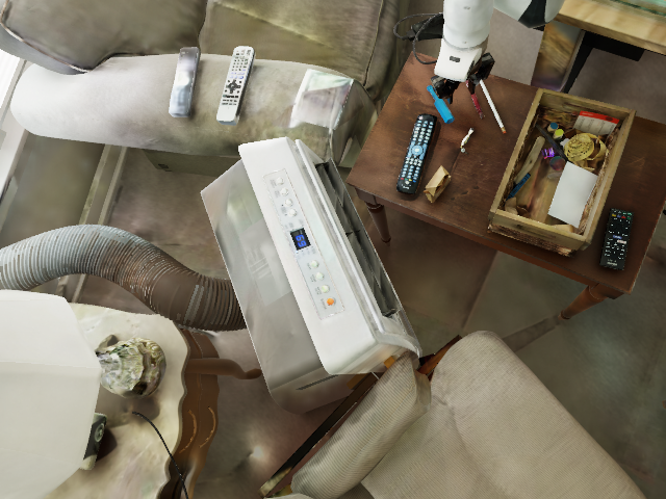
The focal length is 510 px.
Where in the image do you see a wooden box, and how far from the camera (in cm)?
(538,226), 99.8 cm

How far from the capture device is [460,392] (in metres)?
1.155

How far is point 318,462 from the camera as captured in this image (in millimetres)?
1049

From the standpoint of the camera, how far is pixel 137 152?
210.8cm

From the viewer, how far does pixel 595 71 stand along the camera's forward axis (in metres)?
1.792

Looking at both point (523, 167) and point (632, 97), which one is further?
point (632, 97)

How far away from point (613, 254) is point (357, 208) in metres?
0.939

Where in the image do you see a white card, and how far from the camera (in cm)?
[568,206], 109.1 cm

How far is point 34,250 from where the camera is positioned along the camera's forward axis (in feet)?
4.097

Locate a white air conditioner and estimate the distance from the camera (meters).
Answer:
(298, 299), 0.911 meters

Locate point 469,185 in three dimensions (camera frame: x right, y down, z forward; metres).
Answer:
(0.315, -0.147, 1.175)

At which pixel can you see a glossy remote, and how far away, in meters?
[187,74], 1.239 meters

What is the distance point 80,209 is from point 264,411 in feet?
3.444

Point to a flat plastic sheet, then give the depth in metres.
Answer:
(317, 95), 1.175 metres

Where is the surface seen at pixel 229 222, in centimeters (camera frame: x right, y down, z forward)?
(-20.9, -5.3, 102.9)

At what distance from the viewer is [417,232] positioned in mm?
1768

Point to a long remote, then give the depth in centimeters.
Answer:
(407, 186), 117.5 centimeters

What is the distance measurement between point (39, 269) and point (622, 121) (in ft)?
4.510

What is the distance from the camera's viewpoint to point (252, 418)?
5.620 ft

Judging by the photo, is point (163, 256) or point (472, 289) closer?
point (163, 256)

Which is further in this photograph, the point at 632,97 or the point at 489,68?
the point at 632,97

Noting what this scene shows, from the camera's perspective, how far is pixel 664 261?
5.183 feet

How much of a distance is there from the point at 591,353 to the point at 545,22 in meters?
1.047
